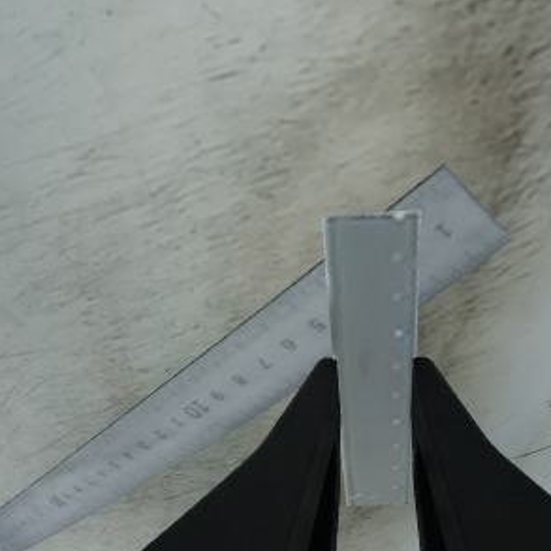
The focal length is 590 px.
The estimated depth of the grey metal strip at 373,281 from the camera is 0.09 m.
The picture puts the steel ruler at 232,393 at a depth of 0.16 m.
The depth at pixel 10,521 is 0.24 m.
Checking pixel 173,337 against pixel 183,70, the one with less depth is pixel 183,70.
